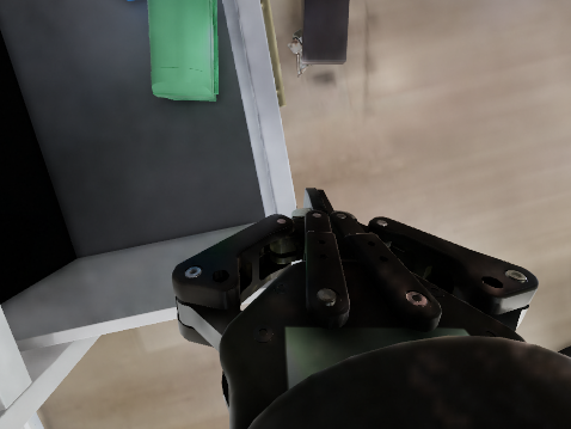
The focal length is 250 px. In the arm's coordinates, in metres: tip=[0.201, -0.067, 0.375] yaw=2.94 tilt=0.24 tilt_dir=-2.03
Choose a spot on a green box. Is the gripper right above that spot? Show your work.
Green box: at (179, 77)
Going straight down, the gripper lands at: (274, 166)
Gap right in the image ≈ -0.134 m
Gap up in the image ≈ 0.120 m
Image right, in the arm's axes = (cos(yaw), sin(yaw)) = (cos(2.94), sin(2.94)) = (-0.980, 0.200)
Image up, in the arm's axes = (-sin(yaw), cos(yaw)) = (-0.200, -0.980)
Move = gap right × image right + gap up × image up = -0.134 × (-0.980, 0.200) + 0.120 × (-0.200, -0.980) = (0.107, -0.144) m
Target = tip + move = (0.201, -0.067) + (0.107, -0.144) = (0.308, -0.211) m
Length of the move = √(0.107² + (-0.144)²) = 0.179 m
Lined up (within 0.02 m)? 0.179 ≥ 0.02, so no
